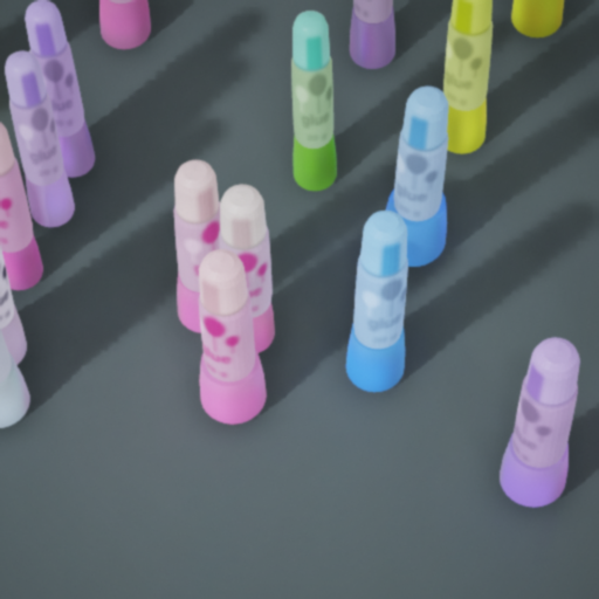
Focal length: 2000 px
What's the z-distance of the pink glue tube at pixel 240,360 from the camera (mm)? Spell it out. Answer: Five hundred ninety-six millimetres
Depth estimate for point 385,40, please. Report lengths in mm. Spell it out. Answer: Six hundred ninety-four millimetres
What distance is the blue glue tube at pixel 417,198 from the camera at (mm)? Spell it out. Answer: Six hundred twenty-seven millimetres
